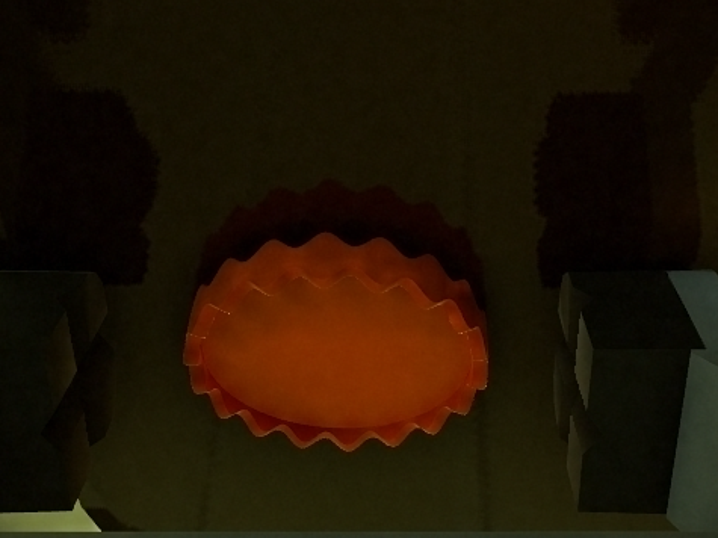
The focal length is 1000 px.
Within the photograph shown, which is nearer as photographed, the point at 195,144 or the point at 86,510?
the point at 195,144

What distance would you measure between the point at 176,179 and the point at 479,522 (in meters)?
0.077

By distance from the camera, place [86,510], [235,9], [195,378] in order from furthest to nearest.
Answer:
1. [86,510]
2. [195,378]
3. [235,9]

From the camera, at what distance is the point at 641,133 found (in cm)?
8.7

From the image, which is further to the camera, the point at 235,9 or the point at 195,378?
the point at 195,378

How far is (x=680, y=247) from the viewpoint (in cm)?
9.8

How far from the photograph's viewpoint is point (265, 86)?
8.4 cm

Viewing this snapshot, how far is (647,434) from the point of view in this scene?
0.087m

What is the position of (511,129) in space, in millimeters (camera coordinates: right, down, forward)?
(13, -12, 87)

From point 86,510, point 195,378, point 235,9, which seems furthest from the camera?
point 86,510

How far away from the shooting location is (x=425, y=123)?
0.087 meters

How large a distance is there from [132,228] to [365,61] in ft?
0.103

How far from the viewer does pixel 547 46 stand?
0.080 meters

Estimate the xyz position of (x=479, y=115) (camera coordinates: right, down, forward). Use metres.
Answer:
(0.011, -0.013, 0.086)

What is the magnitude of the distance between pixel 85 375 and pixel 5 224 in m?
0.017

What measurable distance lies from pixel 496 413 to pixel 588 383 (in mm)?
38

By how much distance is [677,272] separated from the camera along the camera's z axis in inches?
3.74

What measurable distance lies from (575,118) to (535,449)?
5.7 cm

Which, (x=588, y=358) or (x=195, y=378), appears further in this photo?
(x=195, y=378)

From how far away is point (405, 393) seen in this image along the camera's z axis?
0.112 meters

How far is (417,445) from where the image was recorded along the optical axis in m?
0.129

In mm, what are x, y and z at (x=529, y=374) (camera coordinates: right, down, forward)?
(20, 12, 116)

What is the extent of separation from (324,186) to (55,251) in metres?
0.029
